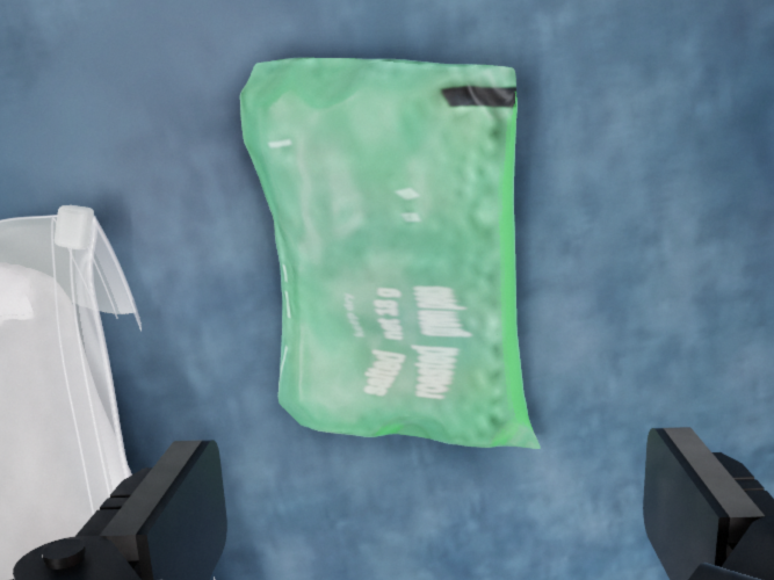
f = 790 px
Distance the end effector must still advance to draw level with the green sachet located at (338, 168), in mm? 54
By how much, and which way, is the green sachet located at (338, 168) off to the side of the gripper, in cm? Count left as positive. 2.2
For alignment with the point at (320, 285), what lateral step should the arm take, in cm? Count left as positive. 2.8
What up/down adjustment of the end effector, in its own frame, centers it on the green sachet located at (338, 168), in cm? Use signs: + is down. -5.3
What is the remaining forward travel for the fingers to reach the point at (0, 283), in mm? 50
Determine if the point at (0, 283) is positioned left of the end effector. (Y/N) Y.
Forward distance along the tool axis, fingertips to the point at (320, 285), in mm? 56
